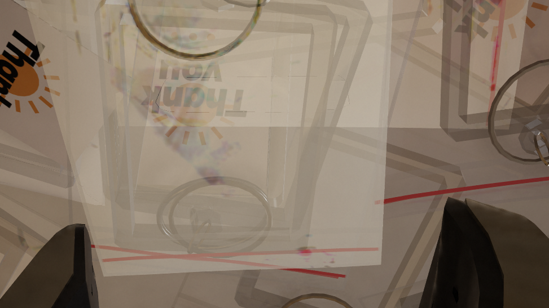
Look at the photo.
> which one is more distant the spot at <25, 275> or the spot at <11, 54>
The spot at <11, 54>.
> which one is more distant the spot at <51, 101> or the spot at <459, 209>
The spot at <51, 101>.
> which one is more distant the spot at <79, 263> or the spot at <30, 72>
The spot at <30, 72>.
> Give the depth of the spot at <51, 146> relative to the camera. Answer in m.
0.164 m.
